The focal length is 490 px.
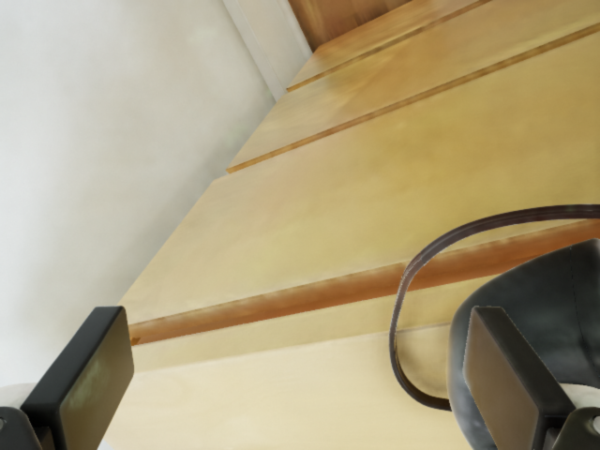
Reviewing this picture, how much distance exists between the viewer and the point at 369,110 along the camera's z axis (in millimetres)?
437

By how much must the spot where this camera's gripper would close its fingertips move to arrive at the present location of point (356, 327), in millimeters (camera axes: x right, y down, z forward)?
(24, 18, 64)

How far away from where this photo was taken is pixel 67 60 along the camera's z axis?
0.452 meters

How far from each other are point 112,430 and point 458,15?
554 mm

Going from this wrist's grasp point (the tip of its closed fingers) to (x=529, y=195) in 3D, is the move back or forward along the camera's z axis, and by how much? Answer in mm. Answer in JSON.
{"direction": "forward", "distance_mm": 84}

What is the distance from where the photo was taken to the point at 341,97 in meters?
0.516

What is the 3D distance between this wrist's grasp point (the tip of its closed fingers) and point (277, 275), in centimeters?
13.7

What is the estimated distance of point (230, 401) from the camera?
0.819ft

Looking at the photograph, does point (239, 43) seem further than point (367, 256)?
Yes

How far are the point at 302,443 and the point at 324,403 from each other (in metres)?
0.042

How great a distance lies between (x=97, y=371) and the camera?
4.10 inches

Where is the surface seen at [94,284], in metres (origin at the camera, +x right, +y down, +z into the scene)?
(-0.176, 0.051, 0.419)

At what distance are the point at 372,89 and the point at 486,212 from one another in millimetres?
287

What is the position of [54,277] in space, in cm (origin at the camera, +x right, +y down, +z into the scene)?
(-19.5, 4.1, 38.9)

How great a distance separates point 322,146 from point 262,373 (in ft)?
0.752

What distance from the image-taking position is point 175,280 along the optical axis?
1.096ft

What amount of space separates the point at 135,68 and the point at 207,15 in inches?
8.06

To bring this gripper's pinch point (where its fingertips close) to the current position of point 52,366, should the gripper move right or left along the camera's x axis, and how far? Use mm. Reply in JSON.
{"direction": "left", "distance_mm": 49}

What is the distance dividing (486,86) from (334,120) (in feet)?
0.504

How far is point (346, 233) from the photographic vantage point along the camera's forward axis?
0.897 feet

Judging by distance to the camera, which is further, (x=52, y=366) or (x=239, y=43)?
(x=239, y=43)

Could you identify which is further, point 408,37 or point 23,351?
point 408,37

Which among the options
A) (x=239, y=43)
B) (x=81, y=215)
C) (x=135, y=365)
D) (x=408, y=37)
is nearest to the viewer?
(x=135, y=365)

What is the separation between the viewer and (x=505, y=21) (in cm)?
45.4

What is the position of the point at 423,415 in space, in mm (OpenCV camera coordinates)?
(54, 84, 215)

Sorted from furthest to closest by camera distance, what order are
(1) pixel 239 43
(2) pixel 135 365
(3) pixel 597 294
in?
1. (1) pixel 239 43
2. (2) pixel 135 365
3. (3) pixel 597 294

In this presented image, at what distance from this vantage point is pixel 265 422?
25.2cm
